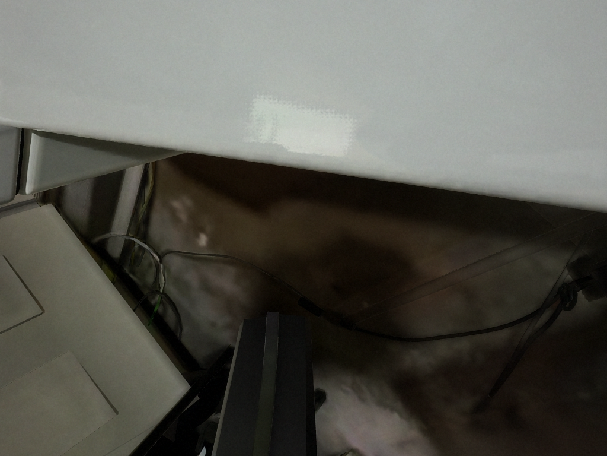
Could you estimate how far the spot at <44, 1> is from the fingertips of the gripper in cm? Number only.
=> 7.2
To grab the spot at <31, 169>, do I steer left or right?
=> left
How far forward of the tool tip is the spot at <223, 83>, along the tool axis in cm? Number only.
=> 0.8
wrist view, how much up or down to line the jaws with the spot at <223, 83> in cm? Number only. Use signs: + is up.
=> 4.7
